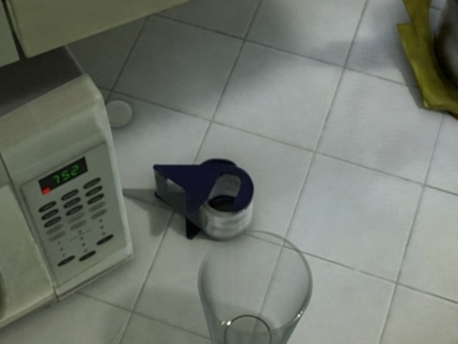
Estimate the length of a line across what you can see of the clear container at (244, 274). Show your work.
Actual span ≈ 8.4 cm
Edges: (204, 313), (312, 286)
Span in the image = √((312 − 204)² + (313 − 286)²) = 111 px
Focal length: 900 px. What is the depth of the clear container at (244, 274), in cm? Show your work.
Depth = focal length × actual span / span in the image = 900 × 8.4 / 111 = 68.1 cm
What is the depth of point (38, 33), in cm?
51.0
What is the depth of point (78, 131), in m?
0.616
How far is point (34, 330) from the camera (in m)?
0.808
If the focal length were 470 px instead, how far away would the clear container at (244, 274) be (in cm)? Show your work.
Depth = focal length × actual span / span in the image = 470 × 8.4 / 111 = 35.6 cm
